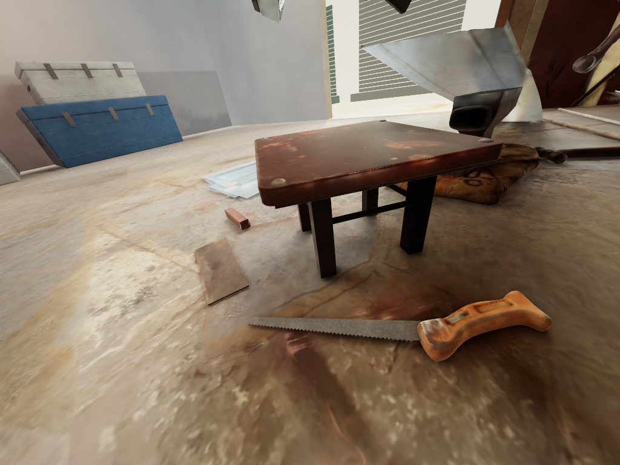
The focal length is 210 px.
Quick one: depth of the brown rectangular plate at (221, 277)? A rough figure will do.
Approximately 16 inches.

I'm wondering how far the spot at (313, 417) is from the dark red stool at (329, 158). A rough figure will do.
Approximately 11 inches.

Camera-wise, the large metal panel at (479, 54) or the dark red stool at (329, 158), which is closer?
The dark red stool.

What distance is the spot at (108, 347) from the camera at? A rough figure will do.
Approximately 12 inches.

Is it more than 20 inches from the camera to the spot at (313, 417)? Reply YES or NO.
NO.

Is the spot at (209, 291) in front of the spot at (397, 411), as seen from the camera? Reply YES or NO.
NO.

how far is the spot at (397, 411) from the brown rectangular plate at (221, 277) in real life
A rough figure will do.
Approximately 13 inches.

